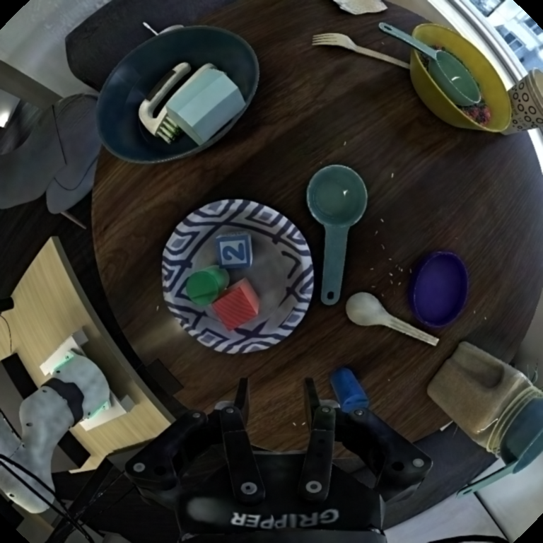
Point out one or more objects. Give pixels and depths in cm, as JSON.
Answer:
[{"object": "yellow bowl", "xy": [422, 88], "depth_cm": 21.0}, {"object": "blue purple jar lid", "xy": [434, 277], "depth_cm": 26.6}, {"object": "large jar", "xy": [480, 384], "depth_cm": 20.5}, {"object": "teal measuring scoop", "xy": [337, 184], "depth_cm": 25.0}, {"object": "blue cylinder", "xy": [345, 383], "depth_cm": 24.7}]

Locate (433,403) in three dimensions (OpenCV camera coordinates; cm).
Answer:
(24.8, 20.3, 29.2)

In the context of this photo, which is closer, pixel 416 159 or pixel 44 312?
pixel 416 159

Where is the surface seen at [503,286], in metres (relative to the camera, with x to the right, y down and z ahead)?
(0.361, 0.024, 0.272)

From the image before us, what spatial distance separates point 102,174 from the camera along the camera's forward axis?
9.96 inches

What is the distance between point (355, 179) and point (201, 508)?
0.888 feet

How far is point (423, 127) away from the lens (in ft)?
0.812

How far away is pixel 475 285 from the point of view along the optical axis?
0.890 feet

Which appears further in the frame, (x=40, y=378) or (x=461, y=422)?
(x=40, y=378)

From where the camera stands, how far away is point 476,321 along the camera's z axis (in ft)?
0.910

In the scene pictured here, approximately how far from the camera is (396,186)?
0.257m

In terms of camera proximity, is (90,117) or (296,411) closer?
(296,411)

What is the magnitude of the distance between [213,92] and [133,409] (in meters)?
0.751

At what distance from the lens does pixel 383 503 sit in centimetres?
6.2

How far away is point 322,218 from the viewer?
252 millimetres

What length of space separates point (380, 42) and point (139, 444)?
110.7 centimetres

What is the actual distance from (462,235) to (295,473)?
0.333m

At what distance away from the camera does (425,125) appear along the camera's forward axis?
0.810ft
